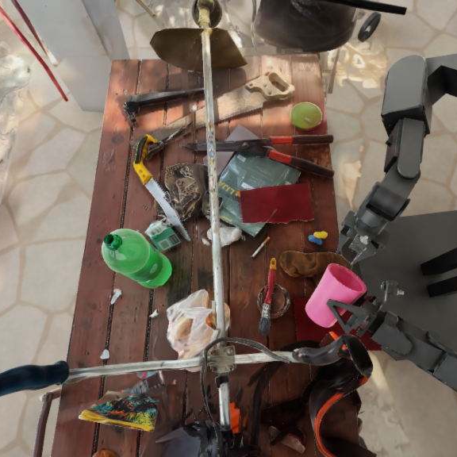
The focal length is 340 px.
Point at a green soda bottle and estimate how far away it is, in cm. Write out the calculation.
Location: (134, 259)
Endpoints: (122, 274), (150, 244)
Size in the image = sqrt((150 - 122)**2 + (274 - 244)**2) = 41 px
Real size ~ 9.1 cm
Distance from the camera = focal length * real size / size in the image = 340 * 9.1 / 41 = 75.5 cm
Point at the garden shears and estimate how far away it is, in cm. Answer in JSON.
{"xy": [261, 151], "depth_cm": 106.1}
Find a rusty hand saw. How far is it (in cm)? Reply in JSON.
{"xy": [243, 98], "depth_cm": 114.7}
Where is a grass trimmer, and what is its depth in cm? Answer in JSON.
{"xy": [180, 50], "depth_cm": 115.9}
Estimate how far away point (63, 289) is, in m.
1.75
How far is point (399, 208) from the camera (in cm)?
66.6
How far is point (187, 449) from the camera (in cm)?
77.0
